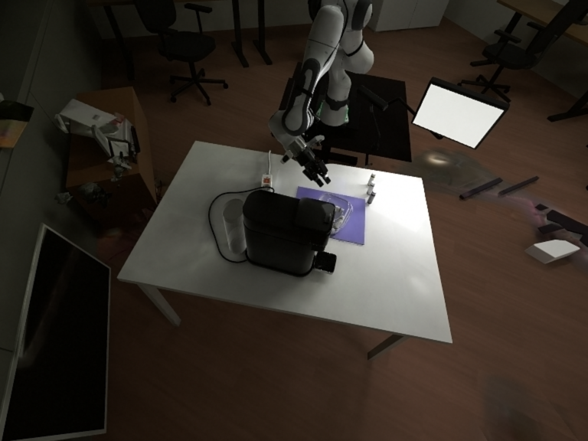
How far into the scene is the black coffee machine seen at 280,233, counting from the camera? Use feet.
about 2.9 feet
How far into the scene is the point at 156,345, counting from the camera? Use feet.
about 5.2 feet
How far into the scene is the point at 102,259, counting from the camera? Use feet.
about 6.1 feet
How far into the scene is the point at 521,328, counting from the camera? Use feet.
about 5.8 feet
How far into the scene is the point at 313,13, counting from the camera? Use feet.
about 3.3 feet
